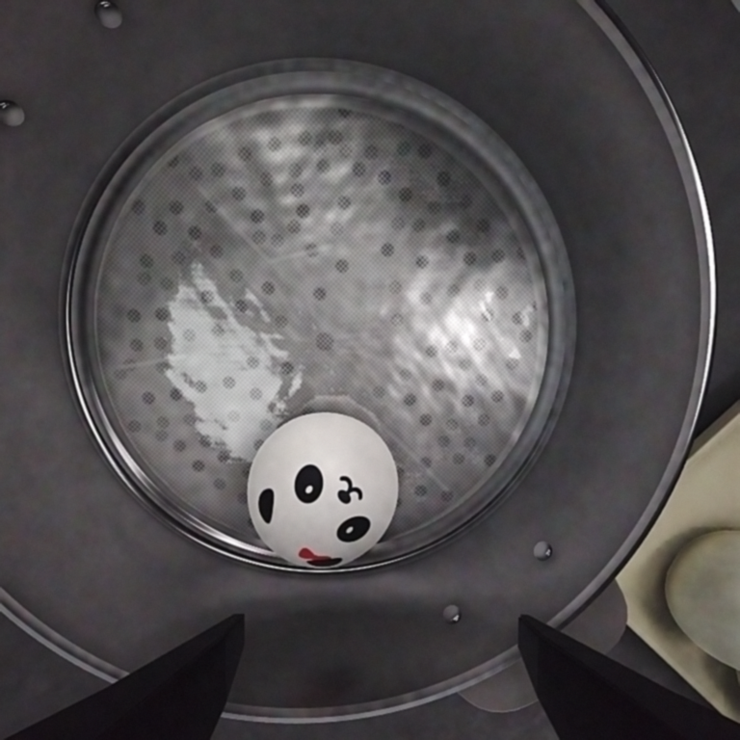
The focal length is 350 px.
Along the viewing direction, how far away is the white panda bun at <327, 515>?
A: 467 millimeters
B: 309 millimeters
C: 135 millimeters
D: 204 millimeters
C
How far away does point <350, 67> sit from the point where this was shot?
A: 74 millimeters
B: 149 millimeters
B
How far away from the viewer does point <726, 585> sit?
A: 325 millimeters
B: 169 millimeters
B
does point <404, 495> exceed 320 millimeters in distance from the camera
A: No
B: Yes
A
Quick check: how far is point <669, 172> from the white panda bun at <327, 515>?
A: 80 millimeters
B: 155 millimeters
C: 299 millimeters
B
